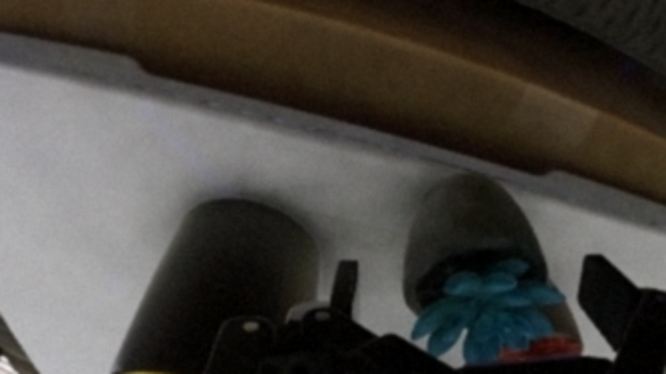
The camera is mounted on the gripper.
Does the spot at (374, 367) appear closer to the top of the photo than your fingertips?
No.
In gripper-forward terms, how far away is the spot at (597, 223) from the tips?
2.2 inches from the fingertips.
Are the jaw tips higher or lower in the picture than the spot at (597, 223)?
The jaw tips are lower in the picture.
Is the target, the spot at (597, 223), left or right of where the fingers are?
The answer is right.
